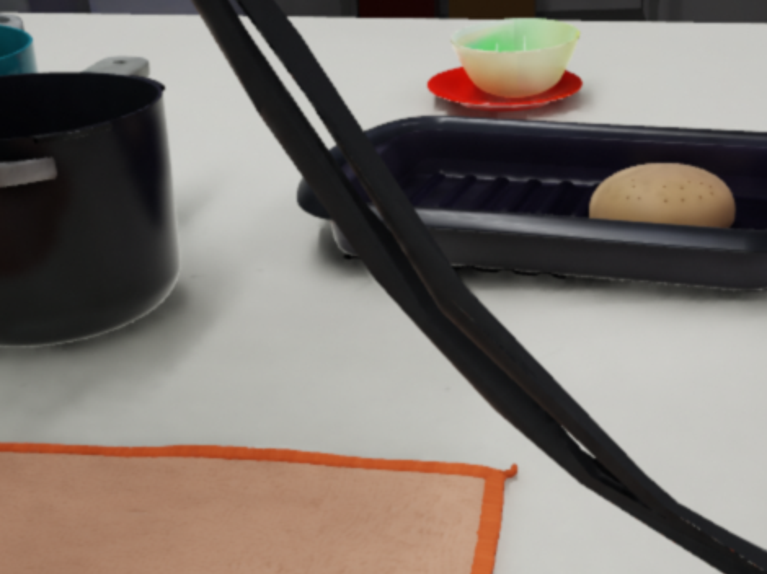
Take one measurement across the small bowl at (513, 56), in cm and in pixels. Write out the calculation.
Real size ≈ 7.0 cm
Opposite edges: (458, 57), (571, 57)
Size in the image = 571 − 458 = 113 px
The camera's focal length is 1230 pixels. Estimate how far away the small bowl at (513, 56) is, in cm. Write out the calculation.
Distance = focal length × real size / size in the image = 1230 × 7.0 / 113 = 76.2 cm
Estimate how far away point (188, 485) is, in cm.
39.4
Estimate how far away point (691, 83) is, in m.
0.824
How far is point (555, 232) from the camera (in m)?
0.512
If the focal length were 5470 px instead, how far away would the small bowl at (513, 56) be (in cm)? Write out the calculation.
Distance = focal length × real size / size in the image = 5470 × 7.0 / 113 = 338.8 cm
